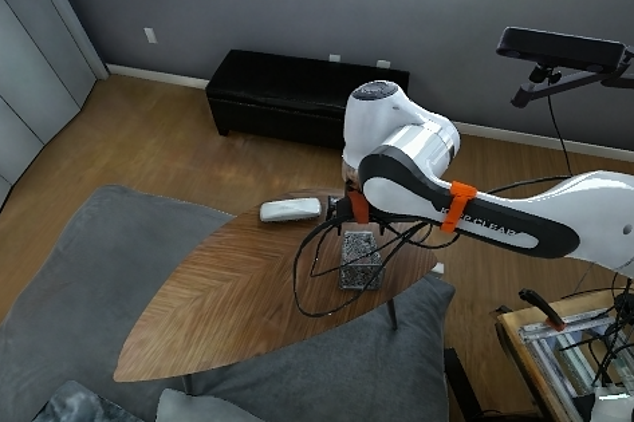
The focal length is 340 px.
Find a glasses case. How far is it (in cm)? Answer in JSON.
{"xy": [280, 208], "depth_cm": 91.5}
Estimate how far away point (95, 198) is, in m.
1.628
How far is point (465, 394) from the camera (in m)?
1.376
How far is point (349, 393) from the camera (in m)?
1.079
